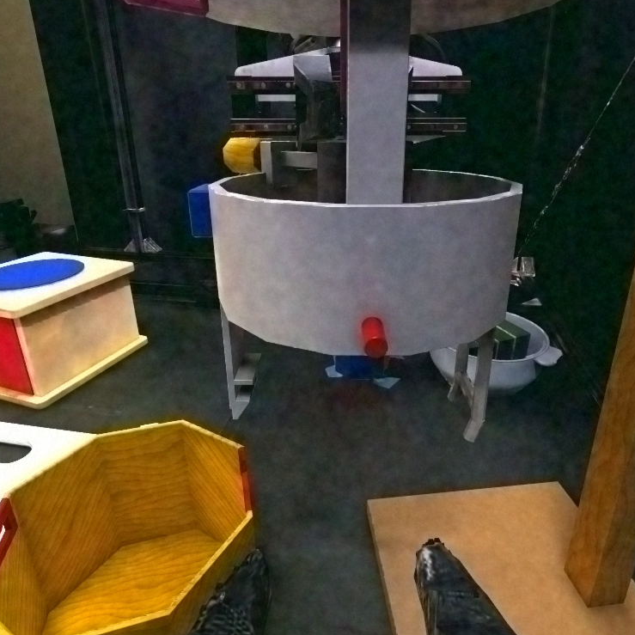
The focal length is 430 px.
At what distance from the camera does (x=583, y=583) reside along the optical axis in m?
0.25

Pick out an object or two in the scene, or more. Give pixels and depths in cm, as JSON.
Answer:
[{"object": "wooden box", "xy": [37, 336], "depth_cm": 43.9}]

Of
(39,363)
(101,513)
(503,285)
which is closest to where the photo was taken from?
(503,285)

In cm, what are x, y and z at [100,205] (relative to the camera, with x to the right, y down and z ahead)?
(-47.4, -24.9, 94.6)

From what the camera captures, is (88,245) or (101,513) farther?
(88,245)

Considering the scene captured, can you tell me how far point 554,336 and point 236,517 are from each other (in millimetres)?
459

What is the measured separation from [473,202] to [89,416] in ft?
1.44

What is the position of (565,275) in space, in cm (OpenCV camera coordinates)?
(34.4, -5.9, 57.6)

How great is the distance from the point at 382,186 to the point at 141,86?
851 millimetres

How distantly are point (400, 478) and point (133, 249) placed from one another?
74.8cm

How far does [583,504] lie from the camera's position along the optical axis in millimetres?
244

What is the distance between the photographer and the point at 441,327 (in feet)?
0.40

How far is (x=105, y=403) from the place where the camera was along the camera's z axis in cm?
45.9

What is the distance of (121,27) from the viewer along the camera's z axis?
75.0 cm

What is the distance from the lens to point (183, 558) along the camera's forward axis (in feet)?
0.98

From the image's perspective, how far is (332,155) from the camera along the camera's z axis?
0.454 feet

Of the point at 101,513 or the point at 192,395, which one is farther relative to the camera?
the point at 192,395

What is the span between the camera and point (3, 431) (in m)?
0.41
